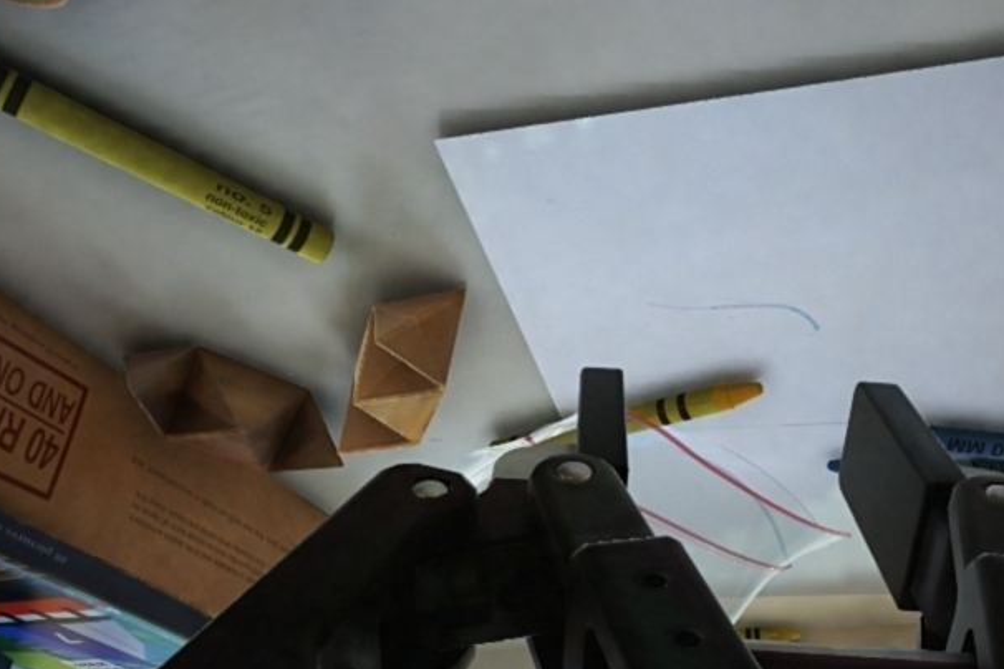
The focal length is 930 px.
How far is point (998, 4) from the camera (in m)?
0.161
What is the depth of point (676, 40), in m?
0.170
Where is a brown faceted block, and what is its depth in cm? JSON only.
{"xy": [400, 386], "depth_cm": 24.0}
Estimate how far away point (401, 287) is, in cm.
23.7
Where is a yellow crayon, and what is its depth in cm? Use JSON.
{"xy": [4, 85], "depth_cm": 17.8}
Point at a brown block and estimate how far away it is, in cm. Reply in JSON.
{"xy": [280, 413], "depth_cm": 27.3}
